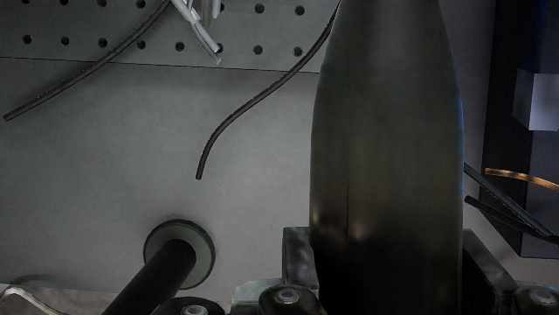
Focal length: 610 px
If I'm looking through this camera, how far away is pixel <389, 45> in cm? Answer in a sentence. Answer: Its depth is about 14.0 cm.
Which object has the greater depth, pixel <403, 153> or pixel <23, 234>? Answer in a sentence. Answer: Pixel <23, 234> is farther.
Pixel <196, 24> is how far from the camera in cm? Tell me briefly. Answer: Approximately 38.1 cm.
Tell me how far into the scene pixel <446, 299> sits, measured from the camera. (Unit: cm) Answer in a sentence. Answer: It's about 14.1 cm away.
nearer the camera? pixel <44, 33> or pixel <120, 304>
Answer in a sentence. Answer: Pixel <120, 304> sits closer.
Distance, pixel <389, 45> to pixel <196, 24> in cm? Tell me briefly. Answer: Roughly 26.0 cm.
